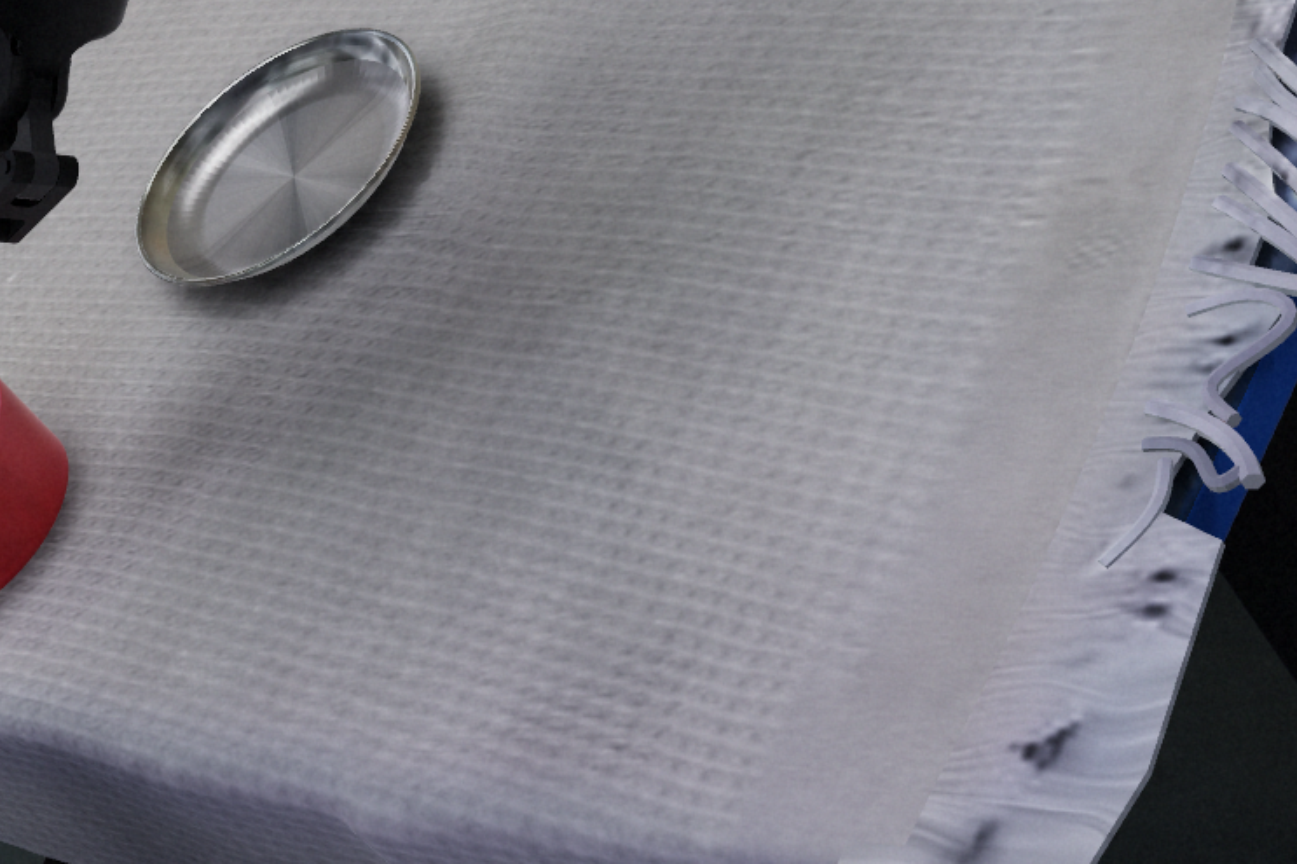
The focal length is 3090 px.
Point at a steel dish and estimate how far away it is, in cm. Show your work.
Location: (360, 88)
Endpoints: (150, 270), (409, 47)
Apparent size = sqrt((409 - 150)^2 + (270 - 47)^2) = 342 px
True size ≈ 13.7 cm
Depth = focal length * true size / apparent size = 3090 * 13.7 / 342 = 123.8 cm
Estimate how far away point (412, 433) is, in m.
1.087
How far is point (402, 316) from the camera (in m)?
1.138
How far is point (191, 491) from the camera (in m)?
1.143
